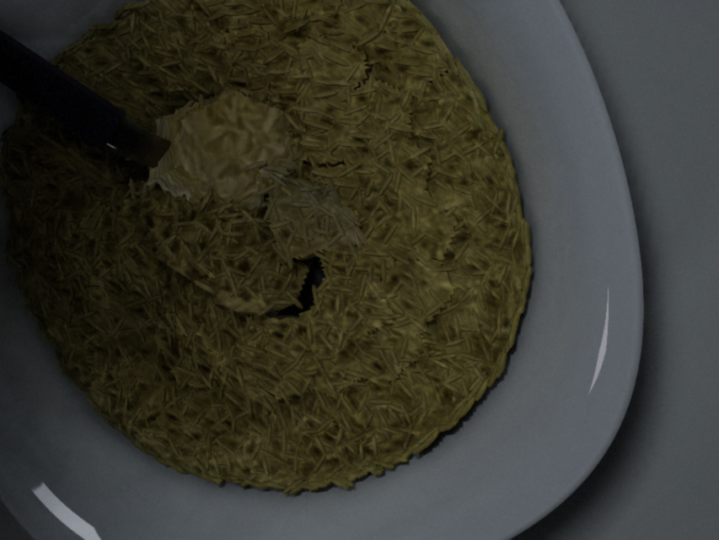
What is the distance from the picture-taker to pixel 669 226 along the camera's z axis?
1.776 feet

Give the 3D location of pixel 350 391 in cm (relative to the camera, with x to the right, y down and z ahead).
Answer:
(-0.3, 3.4, 55.8)

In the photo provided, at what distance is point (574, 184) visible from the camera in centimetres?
51.2

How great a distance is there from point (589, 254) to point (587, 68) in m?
0.05

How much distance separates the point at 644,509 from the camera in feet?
1.83

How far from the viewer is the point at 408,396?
554 mm

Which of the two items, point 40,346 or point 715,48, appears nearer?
point 715,48

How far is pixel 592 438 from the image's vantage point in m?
0.52

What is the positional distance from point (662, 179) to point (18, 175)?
7.33 inches

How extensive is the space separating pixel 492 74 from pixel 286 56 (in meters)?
0.06

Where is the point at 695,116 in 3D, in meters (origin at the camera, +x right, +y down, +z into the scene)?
(0.090, -0.041, 0.534)

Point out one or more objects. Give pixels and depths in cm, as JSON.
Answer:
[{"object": "spoon", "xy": [63, 96], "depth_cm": 55.2}]

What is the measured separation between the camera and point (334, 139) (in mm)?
539

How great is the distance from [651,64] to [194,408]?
16.5 centimetres

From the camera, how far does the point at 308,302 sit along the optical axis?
1.855ft

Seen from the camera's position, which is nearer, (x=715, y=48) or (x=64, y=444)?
(x=715, y=48)

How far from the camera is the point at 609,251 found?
0.51m

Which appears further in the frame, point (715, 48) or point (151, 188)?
point (151, 188)
